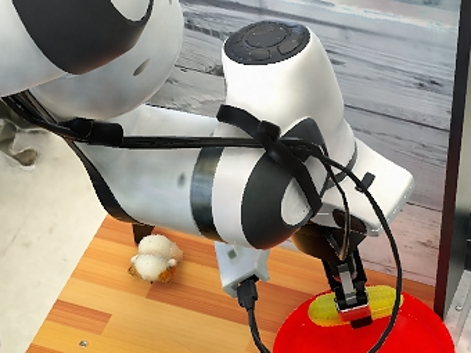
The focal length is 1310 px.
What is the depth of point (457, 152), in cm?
117.2
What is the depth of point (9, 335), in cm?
207.7
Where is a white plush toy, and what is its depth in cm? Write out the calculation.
Position in the image: (150, 266)
Edges: (145, 280), (167, 238)
Size in pixels = sqrt((167 - 145)^2 + (280 - 238)^2) = 47 px
Real size ≈ 5.3 cm
Depth = focal length * real size / size in pixels = 1310 * 5.3 / 47 = 147.7 cm
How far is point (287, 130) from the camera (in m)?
1.01
